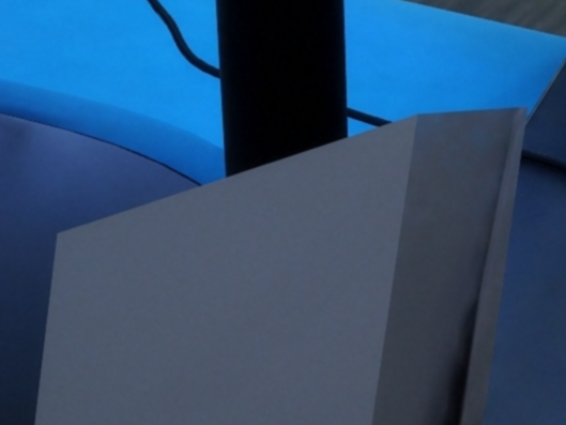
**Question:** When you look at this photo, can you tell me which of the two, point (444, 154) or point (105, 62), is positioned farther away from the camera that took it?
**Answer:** Point (105, 62) is the more distant one.

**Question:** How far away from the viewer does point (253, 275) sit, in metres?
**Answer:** Point (253, 275) sits about 0.832 m away.

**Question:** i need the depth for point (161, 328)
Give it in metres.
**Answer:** 0.826 m or so.

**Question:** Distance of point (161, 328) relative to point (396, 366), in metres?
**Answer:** About 0.070 m.

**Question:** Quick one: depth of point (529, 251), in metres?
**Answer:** Approximately 1.202 m.

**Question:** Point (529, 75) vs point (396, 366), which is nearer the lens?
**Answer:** Point (396, 366) is closest.

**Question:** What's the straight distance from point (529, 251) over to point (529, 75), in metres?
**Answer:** roughly 0.610 m

